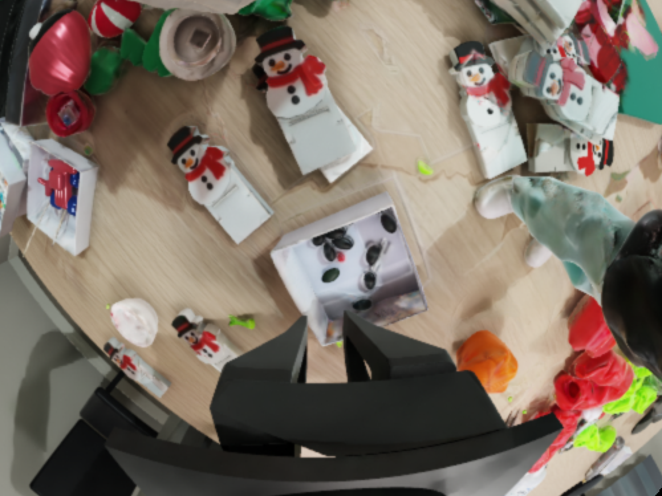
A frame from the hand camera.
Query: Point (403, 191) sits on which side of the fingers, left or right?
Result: right
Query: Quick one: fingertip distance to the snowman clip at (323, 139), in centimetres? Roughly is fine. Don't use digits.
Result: nine centimetres
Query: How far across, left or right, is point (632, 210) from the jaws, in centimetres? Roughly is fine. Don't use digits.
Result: twenty-six centimetres to the right
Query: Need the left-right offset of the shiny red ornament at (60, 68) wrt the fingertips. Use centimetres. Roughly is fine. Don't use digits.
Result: eighteen centimetres to the left
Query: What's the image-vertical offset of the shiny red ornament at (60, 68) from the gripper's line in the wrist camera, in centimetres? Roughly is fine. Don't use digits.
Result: sixteen centimetres up
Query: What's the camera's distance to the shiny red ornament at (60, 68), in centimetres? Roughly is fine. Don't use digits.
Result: thirteen centimetres
